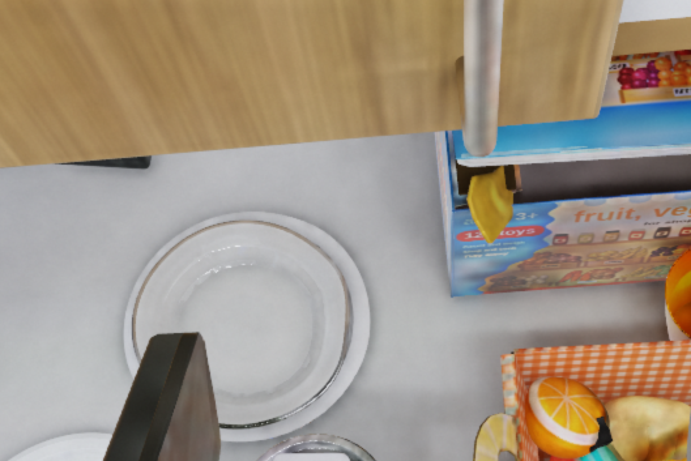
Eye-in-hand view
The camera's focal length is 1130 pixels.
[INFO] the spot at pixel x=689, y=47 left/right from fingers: Right 7 centimeters
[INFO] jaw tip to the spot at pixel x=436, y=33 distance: 15 centimeters
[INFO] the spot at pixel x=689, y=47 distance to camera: 34 centimeters
